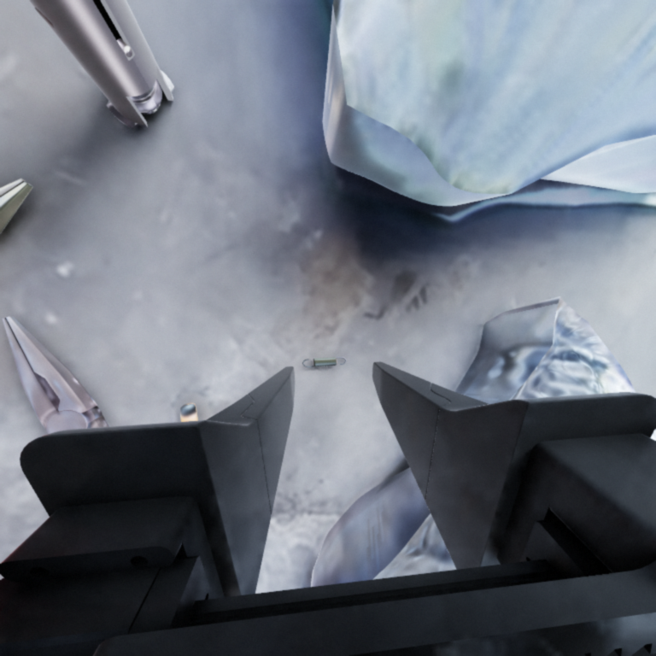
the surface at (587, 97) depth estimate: 0.065 m
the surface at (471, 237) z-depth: 0.154 m
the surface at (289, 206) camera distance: 0.126 m
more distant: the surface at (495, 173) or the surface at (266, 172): the surface at (266, 172)
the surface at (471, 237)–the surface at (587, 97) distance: 0.093 m
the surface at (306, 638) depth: 0.021 m
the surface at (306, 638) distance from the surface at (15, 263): 0.179 m
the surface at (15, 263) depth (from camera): 0.099 m
